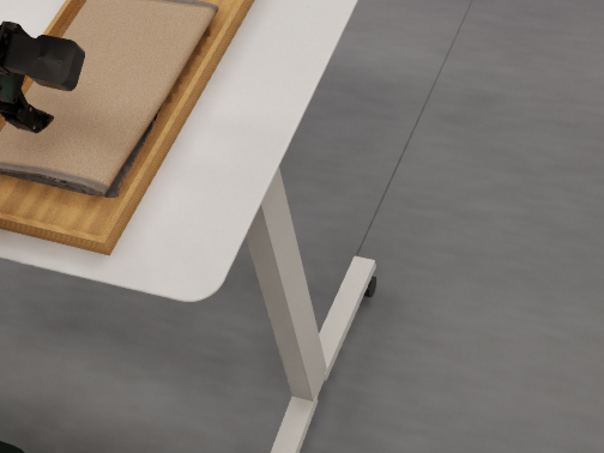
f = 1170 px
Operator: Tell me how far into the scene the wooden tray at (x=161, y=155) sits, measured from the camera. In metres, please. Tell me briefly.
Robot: About 1.46 m from the camera.
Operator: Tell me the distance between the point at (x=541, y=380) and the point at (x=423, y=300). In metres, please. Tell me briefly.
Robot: Around 0.27 m.
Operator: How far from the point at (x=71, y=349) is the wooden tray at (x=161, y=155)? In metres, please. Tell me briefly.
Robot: Looks like 0.93 m.
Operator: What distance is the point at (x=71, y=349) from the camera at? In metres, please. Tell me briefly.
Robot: Somewhere near 2.28 m.
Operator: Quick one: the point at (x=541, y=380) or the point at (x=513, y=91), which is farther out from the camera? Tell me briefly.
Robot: My answer is the point at (x=513, y=91).
